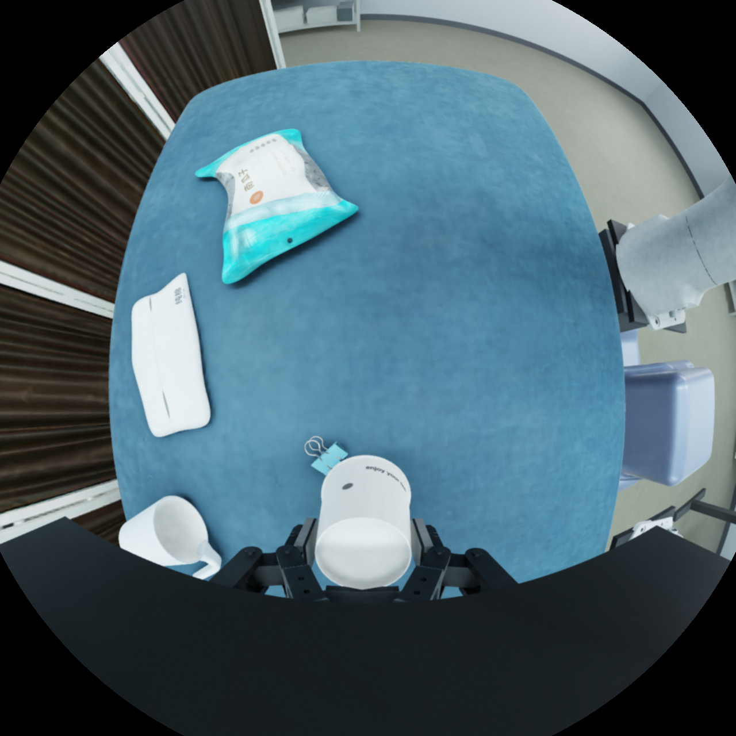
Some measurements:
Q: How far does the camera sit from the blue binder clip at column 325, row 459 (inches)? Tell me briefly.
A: Around 10.3 inches.
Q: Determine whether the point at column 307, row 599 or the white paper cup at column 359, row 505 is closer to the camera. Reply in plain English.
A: The point at column 307, row 599, by the look of it.
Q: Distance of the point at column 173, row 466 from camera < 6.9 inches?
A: no
